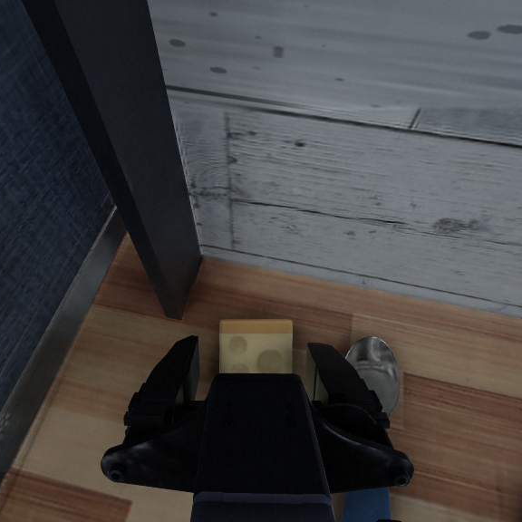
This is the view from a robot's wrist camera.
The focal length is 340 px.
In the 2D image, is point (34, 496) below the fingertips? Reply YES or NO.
YES.
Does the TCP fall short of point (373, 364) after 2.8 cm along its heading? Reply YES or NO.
NO
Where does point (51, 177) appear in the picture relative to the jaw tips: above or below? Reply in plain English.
In the picture, point (51, 177) is above the jaw tips.
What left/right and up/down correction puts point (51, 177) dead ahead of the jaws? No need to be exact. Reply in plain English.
Correction is 12 cm left and 9 cm up.
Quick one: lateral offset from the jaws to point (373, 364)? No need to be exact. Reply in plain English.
Best guess: 7 cm right.
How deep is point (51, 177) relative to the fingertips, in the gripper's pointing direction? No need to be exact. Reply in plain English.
Around 5 cm forward.
